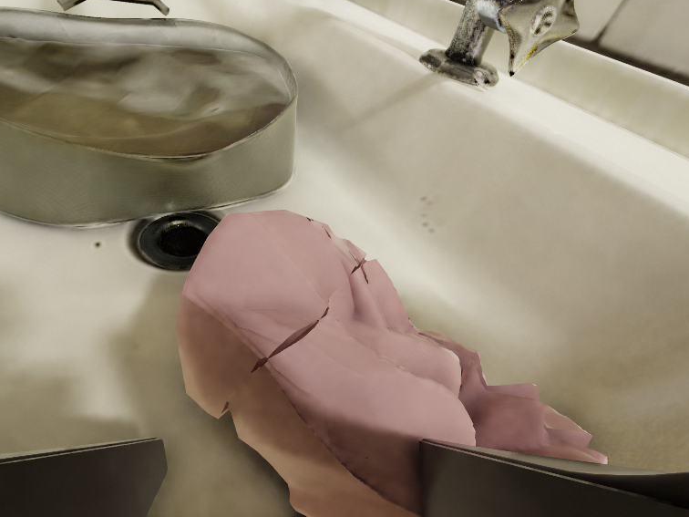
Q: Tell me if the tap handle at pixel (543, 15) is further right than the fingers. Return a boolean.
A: true
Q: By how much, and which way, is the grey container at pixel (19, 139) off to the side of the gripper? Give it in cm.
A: 12.6 centimeters to the left
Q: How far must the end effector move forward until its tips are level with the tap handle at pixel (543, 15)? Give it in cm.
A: around 11.9 centimeters
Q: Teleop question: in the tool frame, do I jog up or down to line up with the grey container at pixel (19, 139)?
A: up
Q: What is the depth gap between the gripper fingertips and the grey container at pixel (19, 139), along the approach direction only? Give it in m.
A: around 0.085 meters
